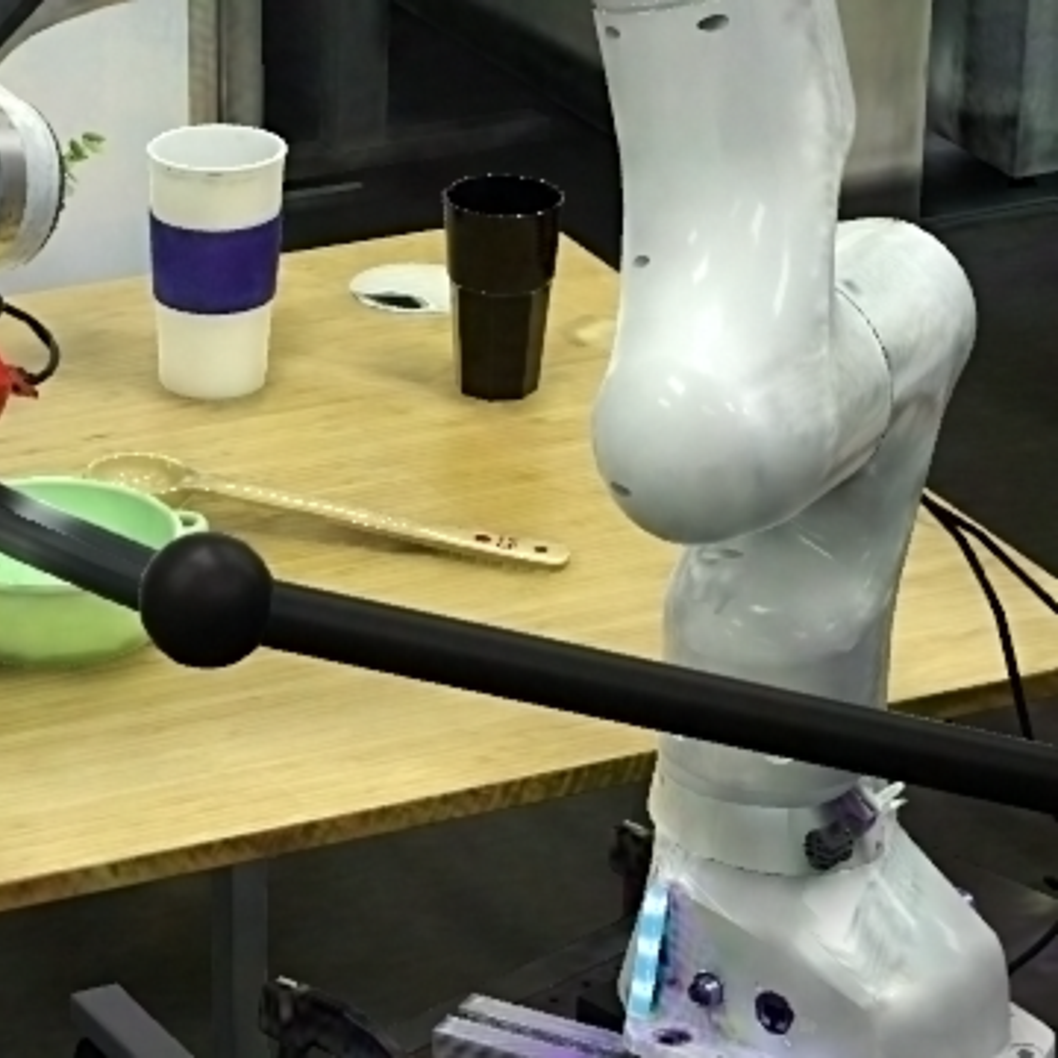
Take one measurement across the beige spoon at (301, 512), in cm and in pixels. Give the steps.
True size: about 30.0 cm
Endpoints: (88, 465), (560, 570)
Size in the image = sqrt((560 - 88)^2 + (570 - 465)^2) = 484 px
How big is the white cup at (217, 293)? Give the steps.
True size: about 17.7 cm
Endpoints: (217, 123), (217, 398)
Size in the image = 398 - 123 = 275 px
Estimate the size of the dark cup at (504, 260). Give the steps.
True size: about 14.4 cm
Endpoints: (504, 174), (504, 398)
Size in the image = 398 - 174 = 224 px
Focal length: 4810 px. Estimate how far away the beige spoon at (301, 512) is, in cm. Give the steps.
Depth = focal length * true size / size in the image = 4810 * 30.0 / 484 = 298.1 cm
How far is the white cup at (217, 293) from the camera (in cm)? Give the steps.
Depth = focal length * true size / size in the image = 4810 * 17.7 / 275 = 309.6 cm
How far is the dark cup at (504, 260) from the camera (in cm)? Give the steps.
Depth = focal length * true size / size in the image = 4810 * 14.4 / 224 = 309.2 cm
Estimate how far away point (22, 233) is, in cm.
244.6
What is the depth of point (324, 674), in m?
2.717
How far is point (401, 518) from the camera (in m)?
2.876
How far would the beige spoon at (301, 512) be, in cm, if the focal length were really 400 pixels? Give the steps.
Depth = focal length * true size / size in the image = 400 * 30.0 / 484 = 24.8 cm
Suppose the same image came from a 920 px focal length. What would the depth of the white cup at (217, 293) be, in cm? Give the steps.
Depth = focal length * true size / size in the image = 920 * 17.7 / 275 = 59.2 cm
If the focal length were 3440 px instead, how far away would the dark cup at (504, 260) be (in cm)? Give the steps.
Depth = focal length * true size / size in the image = 3440 * 14.4 / 224 = 221.1 cm
